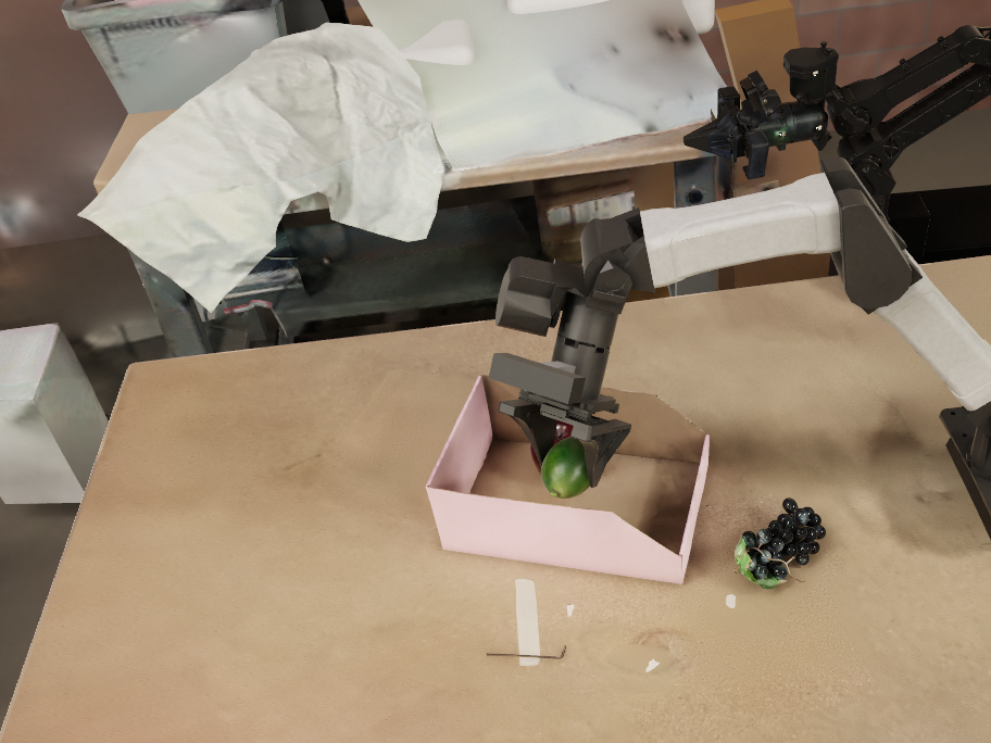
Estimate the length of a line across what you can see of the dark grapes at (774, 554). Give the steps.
True span ≈ 10.6 cm
Opposite edges: (759, 586), (797, 507)
Apparent span = sqrt((797 - 759)^2 + (586 - 507)^2) = 88 px
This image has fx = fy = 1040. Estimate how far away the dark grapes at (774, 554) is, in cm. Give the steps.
Depth = focal length * true span / apparent span = 1040 * 10.6 / 88 = 125.3 cm
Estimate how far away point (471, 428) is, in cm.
135.4
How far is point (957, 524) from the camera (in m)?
1.268
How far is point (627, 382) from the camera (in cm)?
151.9
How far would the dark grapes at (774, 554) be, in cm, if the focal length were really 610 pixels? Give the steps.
Depth = focal length * true span / apparent span = 610 * 10.6 / 88 = 73.5 cm
